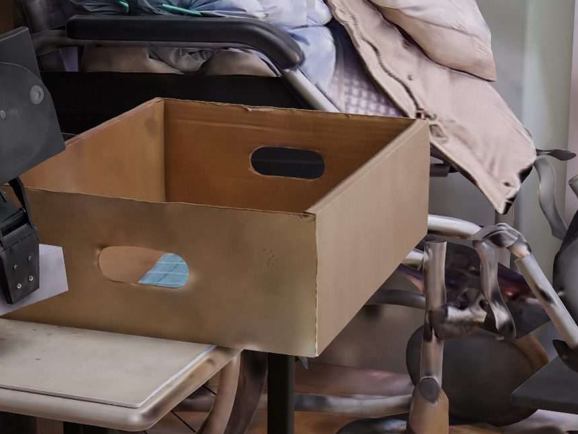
(1) Give me the range from the camera to the wheelchair near (486, 320).
Solution: Close to 1.87 metres.
(2) What depth would a depth sensor at the camera report for the brown cardboard box near (275, 231)?
Solution: I'd say 1.20 metres.
(3) Are the camera and the surface at (278, 377) separated by more than 1 metre? Yes or no?
Solution: yes
(4) distance from camera to the surface at (306, 348)?
Solution: I'd say 1.21 metres.
